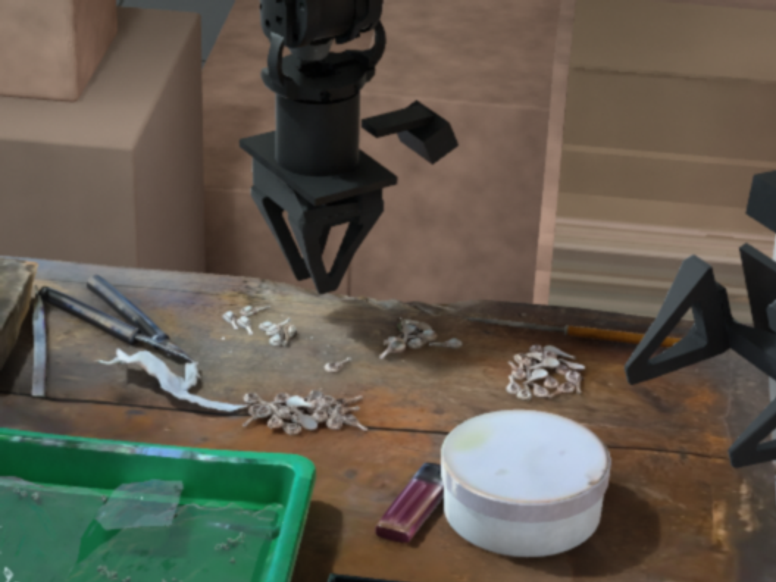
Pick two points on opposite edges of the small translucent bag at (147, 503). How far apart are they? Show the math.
True size ≈ 4.8 cm
Endpoints: (101, 506), (179, 501)
Size in pixels = √((179 - 101)² + (506 - 501)²) = 78 px
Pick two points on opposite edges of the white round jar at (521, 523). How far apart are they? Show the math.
True size ≈ 9.3 cm
Endpoints: (446, 518), (596, 528)
Size in pixels = √((596 - 446)² + (528 - 518)²) = 150 px
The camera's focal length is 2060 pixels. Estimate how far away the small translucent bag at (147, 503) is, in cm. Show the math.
Depth = focal length × true size / size in pixels = 2060 × 4.8 / 78 = 126.8 cm
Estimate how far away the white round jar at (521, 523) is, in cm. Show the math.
Depth = focal length × true size / size in pixels = 2060 × 9.3 / 150 = 127.7 cm
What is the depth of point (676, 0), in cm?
279.8
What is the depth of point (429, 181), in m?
2.962
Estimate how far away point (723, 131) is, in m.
2.640
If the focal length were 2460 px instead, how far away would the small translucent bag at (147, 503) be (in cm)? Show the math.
Depth = focal length × true size / size in pixels = 2460 × 4.8 / 78 = 151.4 cm
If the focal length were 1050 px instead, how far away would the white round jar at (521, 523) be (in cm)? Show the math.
Depth = focal length × true size / size in pixels = 1050 × 9.3 / 150 = 65.1 cm
